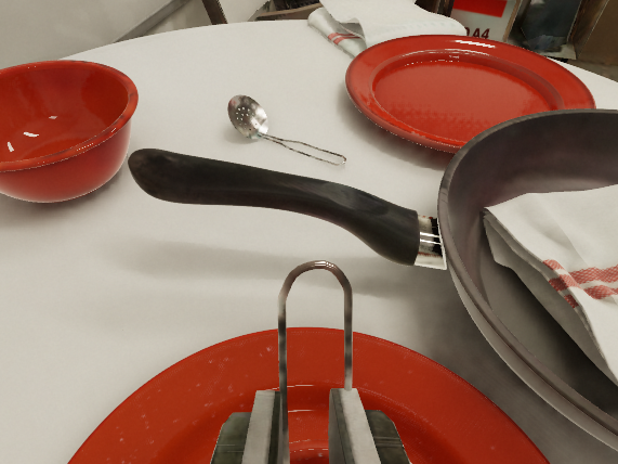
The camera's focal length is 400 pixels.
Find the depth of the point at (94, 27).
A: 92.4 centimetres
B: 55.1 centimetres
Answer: A: 92.4 centimetres
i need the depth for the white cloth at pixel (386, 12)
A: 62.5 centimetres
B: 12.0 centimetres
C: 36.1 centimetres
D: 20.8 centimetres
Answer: A: 62.5 centimetres
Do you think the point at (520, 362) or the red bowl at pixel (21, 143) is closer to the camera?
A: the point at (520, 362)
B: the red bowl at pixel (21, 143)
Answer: A: the point at (520, 362)
